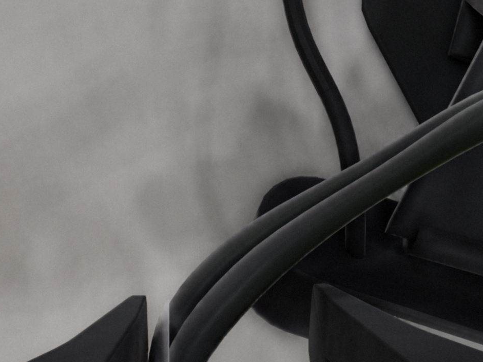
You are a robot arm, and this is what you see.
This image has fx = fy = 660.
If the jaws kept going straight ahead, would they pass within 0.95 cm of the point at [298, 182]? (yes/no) No.
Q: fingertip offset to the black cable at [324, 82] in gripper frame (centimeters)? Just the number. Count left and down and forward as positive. (-2, -4, +2)
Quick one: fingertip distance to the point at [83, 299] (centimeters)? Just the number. 4
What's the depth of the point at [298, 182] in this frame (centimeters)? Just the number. 14
